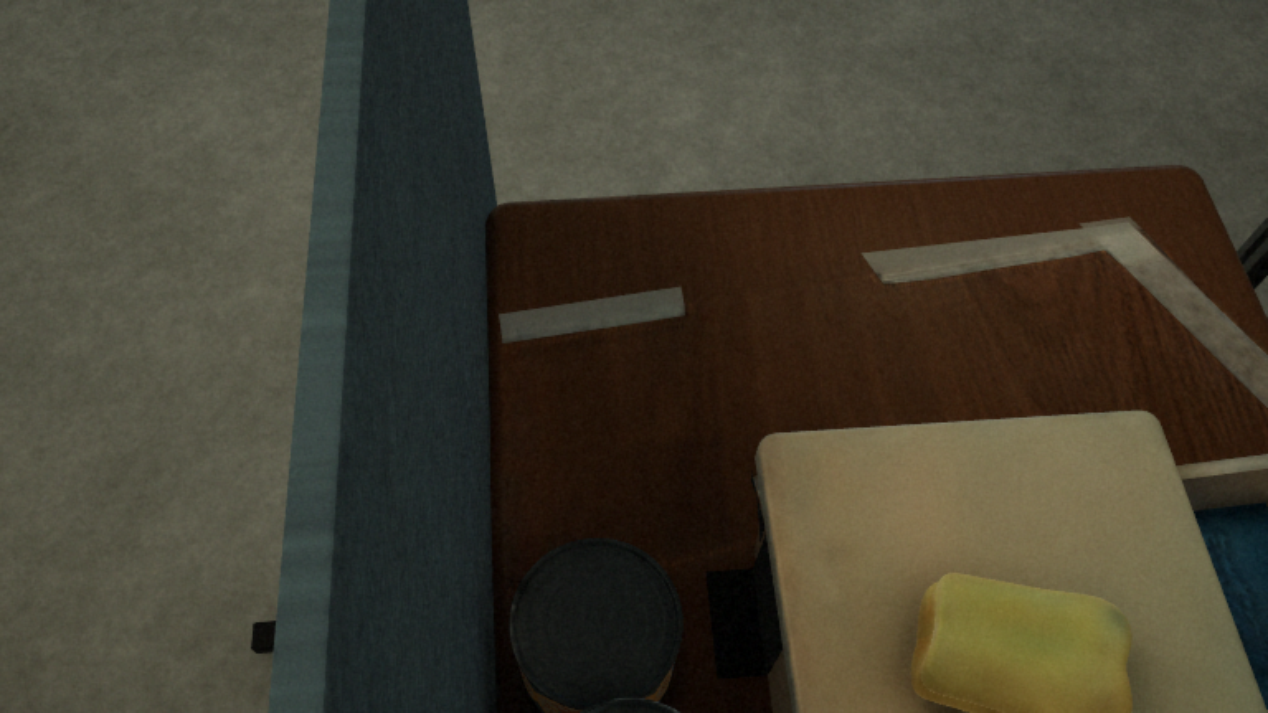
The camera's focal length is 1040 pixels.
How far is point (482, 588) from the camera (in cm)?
40.4
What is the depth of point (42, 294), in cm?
129.3
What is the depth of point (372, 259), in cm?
21.3
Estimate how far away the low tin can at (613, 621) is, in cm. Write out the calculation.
Physical size ≈ 6.4 cm
Edge pixels: (510, 634), (681, 613)
Size in pixels = √((681 − 510)² + (634 − 613)²) = 172 px
Depth = focal length × physical size / size in pixels = 1040 × 6.4 / 172 = 38.7 cm
